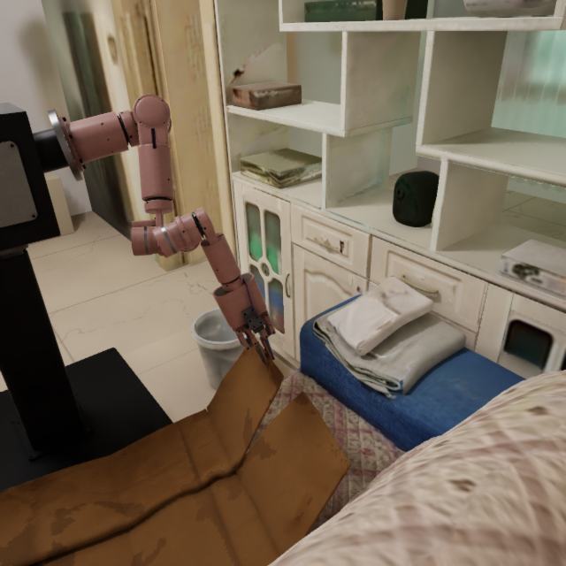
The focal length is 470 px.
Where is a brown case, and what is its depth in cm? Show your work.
Pixel: (250, 99)
Edges: (231, 100), (301, 91)
Span in the image = √((301 − 231)² + (100 − 91)²) = 71 px
Actual span ≈ 26.9 cm
Distance = focal length × actual span ÷ span in the image = 470 × 26.9 ÷ 71 = 178.1 cm
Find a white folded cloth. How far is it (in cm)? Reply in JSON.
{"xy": [377, 323], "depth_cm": 118.8}
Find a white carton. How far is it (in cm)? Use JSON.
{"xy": [538, 270], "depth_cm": 106.1}
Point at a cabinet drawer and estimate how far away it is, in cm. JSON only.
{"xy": [470, 292], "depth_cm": 121.3}
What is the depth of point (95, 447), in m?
1.328
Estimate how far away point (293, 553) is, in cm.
48.2
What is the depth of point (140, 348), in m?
2.272
